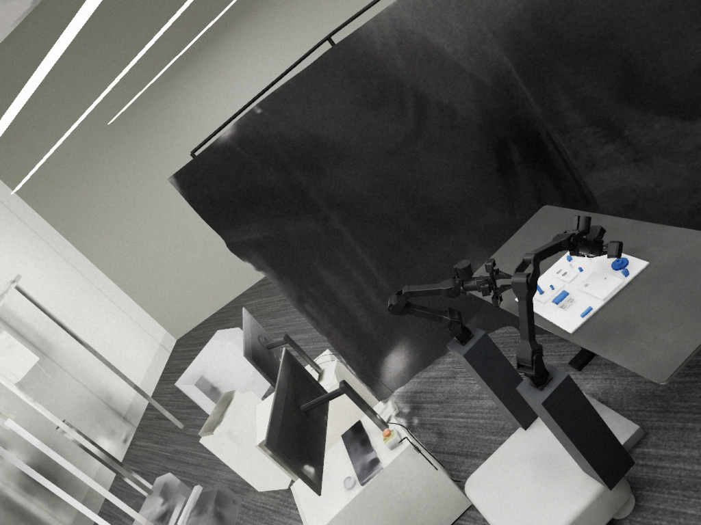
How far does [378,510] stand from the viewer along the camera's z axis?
259.5cm

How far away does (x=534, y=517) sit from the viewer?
224.8 cm

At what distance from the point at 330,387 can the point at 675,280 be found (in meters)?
1.915

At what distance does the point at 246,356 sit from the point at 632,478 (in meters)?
1.895

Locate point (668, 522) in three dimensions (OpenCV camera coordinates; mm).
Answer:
(1173, 961, 2143)

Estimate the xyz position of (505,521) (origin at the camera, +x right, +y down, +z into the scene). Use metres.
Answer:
(0.619, 1.034, 2.318)

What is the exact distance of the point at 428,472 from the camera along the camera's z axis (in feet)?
8.631

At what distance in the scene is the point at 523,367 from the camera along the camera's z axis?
2.022m

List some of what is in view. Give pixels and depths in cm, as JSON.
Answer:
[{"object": "monitor", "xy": [254, 353], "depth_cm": 322.9}]

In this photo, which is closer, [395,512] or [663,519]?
[663,519]

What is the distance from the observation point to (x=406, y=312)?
7.899 ft

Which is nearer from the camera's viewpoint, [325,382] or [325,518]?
[325,518]

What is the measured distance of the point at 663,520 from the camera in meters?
2.161

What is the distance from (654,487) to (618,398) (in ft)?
1.585

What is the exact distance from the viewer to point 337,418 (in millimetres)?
3374

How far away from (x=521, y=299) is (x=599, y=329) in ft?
1.029

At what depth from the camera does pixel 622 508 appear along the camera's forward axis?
7.330 feet

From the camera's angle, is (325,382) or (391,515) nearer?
(391,515)
